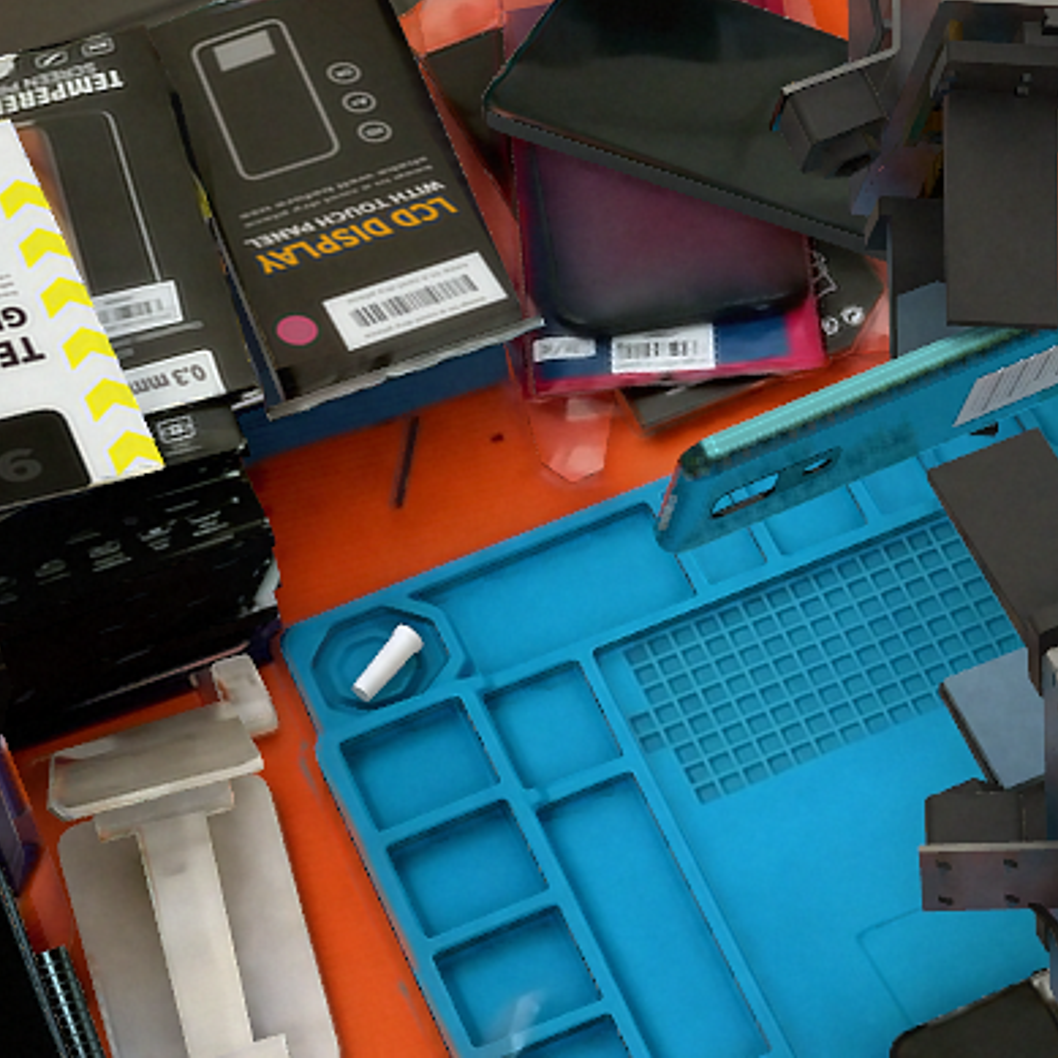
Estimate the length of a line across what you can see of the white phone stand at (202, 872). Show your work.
Physical size ≈ 6.6 cm
Edges: (70, 897), (288, 856)
Size in pixels = sqrt((288 - 70)^2 + (897 - 856)^2) = 222 px
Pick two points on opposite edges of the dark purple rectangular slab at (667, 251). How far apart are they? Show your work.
Physical size ≈ 9.5 cm
Edges: (522, 266), (813, 237)
Size in pixels = sqrt((813 - 522)^2 + (266 - 237)^2) = 292 px
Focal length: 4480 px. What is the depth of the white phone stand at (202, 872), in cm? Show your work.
Distance from the camera = focal length * physical size / size in pixels = 4480 * 6.6 / 222 = 133.2 cm
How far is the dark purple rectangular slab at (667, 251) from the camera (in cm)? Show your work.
Distance from the camera = focal length * physical size / size in pixels = 4480 * 9.5 / 292 = 145.8 cm
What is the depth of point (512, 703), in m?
1.373
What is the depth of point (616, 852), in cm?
133.8
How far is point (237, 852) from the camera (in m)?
1.346
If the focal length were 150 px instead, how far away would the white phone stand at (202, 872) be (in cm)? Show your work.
Distance from the camera = focal length * physical size / size in pixels = 150 * 6.6 / 222 = 4.5 cm
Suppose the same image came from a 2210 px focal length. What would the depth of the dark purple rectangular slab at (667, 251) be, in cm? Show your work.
Distance from the camera = focal length * physical size / size in pixels = 2210 * 9.5 / 292 = 71.9 cm
